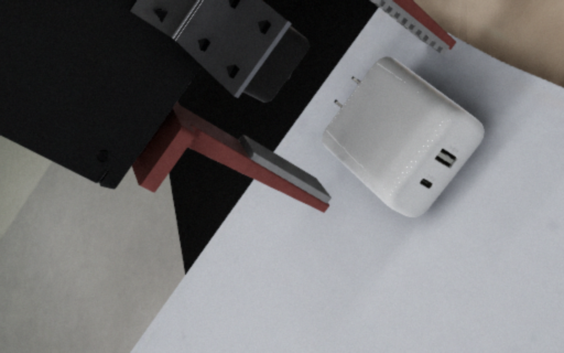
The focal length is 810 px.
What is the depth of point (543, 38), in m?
0.345
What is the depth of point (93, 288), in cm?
149.1
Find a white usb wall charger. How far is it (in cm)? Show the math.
Pixel: (379, 143)
Edges: (349, 97), (452, 178)
Apparent size = sqrt((452 - 349)^2 + (178 - 97)^2) = 131 px
Real size: about 5.4 cm
Depth = focal length * real size / apparent size = 810 * 5.4 / 131 = 33.4 cm
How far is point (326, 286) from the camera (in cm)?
35.5
